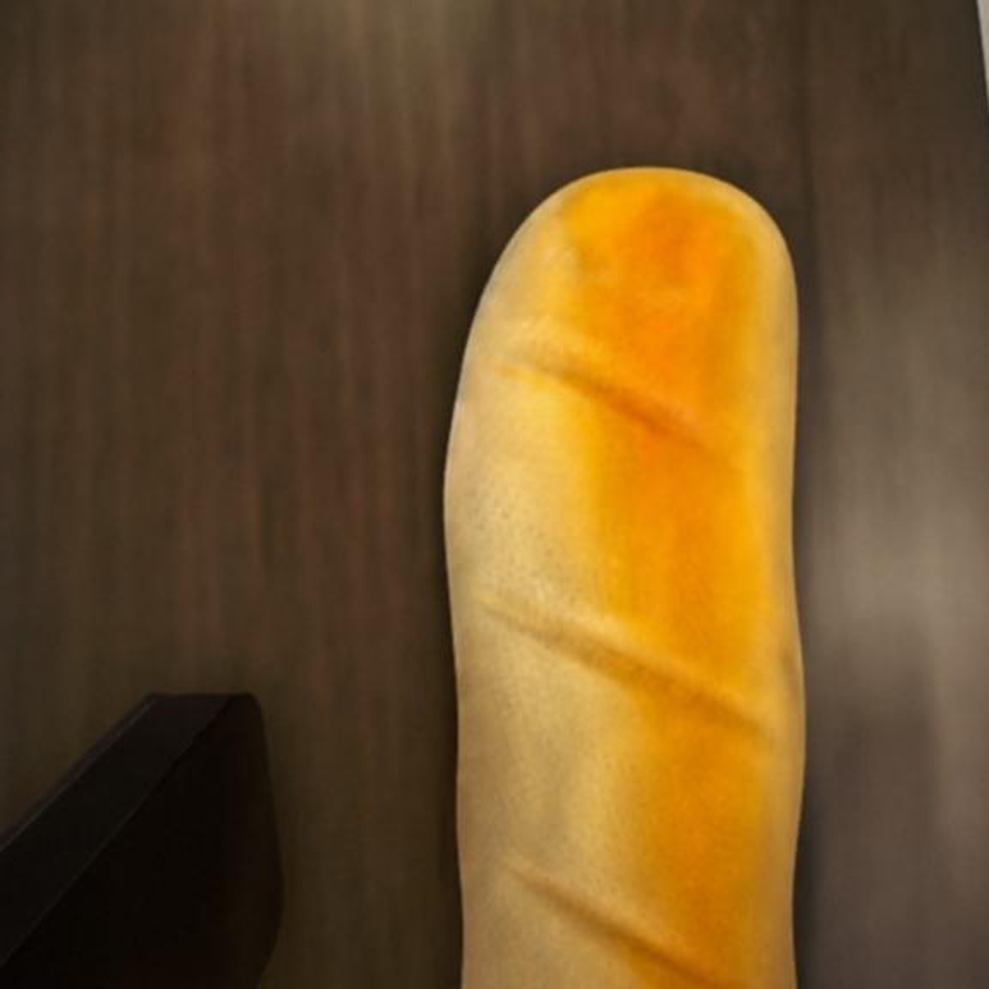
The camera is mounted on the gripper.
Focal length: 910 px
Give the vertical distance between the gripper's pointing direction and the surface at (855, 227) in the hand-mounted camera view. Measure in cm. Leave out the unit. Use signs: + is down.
-4.4

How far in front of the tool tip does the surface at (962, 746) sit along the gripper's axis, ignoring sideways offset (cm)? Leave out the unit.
1.8

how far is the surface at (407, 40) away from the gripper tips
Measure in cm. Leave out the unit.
8.3

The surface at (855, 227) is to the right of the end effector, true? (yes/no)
Yes

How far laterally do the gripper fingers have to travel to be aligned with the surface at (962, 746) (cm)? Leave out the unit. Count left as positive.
-3.2

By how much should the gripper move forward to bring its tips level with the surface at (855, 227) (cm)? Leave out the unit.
3.8

